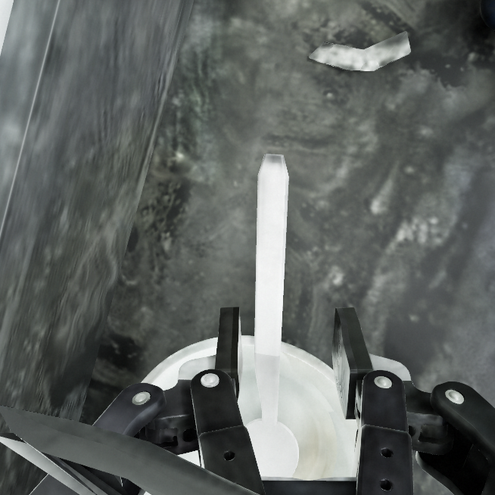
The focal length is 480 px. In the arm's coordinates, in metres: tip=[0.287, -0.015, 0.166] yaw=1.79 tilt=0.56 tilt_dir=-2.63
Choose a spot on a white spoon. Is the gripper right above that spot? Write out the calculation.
White spoon: pixel (279, 442)
Where the gripper would land: (301, 315)
Gap right in the picture: about -0.010 m
Gap up in the picture: about -0.061 m
Picture right, in the arm's axes = (cos(yaw), sin(yaw)) = (cos(1.79), sin(1.79)) = (-0.217, 0.976)
Picture up, in the arm's axes = (-sin(yaw), cos(yaw)) = (-0.976, -0.217)
Move = gap right * picture right + gap up * picture up = -0.010 * (-0.217, 0.976) + (-0.061) * (-0.976, -0.217) = (0.062, 0.003) m
Goal = tip + move = (0.287, -0.015) + (0.062, 0.003) = (0.349, -0.012) m
Length of the move = sqrt(0.062^2 + 0.003^2) = 0.062 m
Lined up (within 0.02 m)? 0.062 >= 0.02, so no
